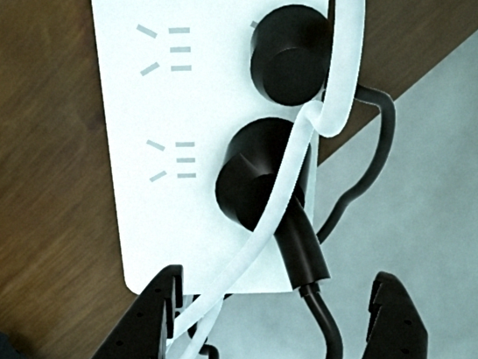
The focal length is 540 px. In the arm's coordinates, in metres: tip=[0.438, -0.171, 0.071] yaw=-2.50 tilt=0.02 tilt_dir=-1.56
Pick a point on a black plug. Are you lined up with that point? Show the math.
Black plug: at (290, 49)
Spot straight below the gripper: (233, 206)
Offset right in the image: about 0.016 m
Offset up in the image: about 0.055 m
Image right, in the arm's axes = (cos(yaw), sin(yaw)) = (cos(-2.50), sin(-2.50)) = (-0.801, -0.598)
Image up, in the arm's axes = (-sin(yaw), cos(yaw)) = (0.598, -0.801)
Move = offset right * image right + offset up * image up = 0.016 * (-0.801, -0.598) + 0.055 * (0.598, -0.801) = (0.020, -0.054) m
Target = tip + move = (0.438, -0.171) + (0.020, -0.054) = (0.458, -0.225) m
Length of the move = sqrt(0.020^2 + (-0.054)^2) = 0.058 m
Lined up (within 0.02 m)? 0.058 >= 0.02, so no
